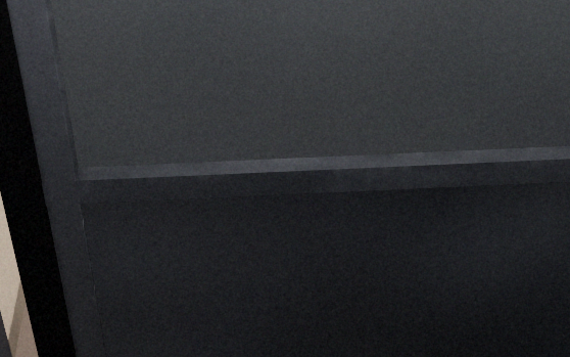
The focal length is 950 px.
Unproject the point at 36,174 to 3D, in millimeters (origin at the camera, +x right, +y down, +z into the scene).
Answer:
(-157, -3, 601)

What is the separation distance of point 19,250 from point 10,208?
0.036 metres

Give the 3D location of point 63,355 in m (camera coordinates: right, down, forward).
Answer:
(-0.163, 0.130, 0.700)

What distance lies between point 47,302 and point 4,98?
0.168 metres

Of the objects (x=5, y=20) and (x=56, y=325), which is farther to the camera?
(x=56, y=325)

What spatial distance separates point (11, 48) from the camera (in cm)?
54.7

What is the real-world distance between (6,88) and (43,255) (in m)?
0.131

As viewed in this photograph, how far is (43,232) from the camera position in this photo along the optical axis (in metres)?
0.629

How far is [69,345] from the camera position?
0.694 m

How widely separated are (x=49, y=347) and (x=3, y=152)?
0.569ft

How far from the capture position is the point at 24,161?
594 millimetres

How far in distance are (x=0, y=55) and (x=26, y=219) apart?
12.2 centimetres

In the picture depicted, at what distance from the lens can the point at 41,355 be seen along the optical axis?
27.49 inches

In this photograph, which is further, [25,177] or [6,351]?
[6,351]

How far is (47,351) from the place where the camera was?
2.284 ft

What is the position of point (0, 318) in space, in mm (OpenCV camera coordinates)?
(-202, 99, 676)

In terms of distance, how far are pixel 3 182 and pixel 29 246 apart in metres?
0.054

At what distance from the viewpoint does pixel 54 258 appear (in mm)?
643

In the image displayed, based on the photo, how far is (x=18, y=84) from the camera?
0.561 metres

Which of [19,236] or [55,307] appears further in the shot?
[55,307]

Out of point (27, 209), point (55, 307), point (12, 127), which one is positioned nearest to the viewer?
point (12, 127)

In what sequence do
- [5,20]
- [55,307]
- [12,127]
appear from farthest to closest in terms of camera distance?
[55,307] → [12,127] → [5,20]

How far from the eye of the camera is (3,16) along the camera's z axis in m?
0.535
